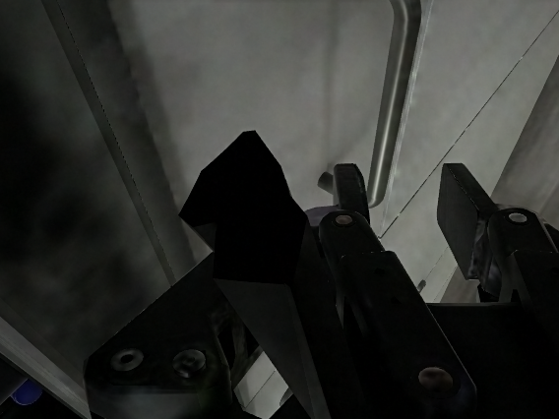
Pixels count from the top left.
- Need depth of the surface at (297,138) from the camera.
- Around 18.9 cm.
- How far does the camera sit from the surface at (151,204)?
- About 16.1 cm from the camera.
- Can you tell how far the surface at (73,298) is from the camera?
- It's roughly 11.5 cm from the lens.
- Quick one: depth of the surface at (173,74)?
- Estimated at 12.0 cm.
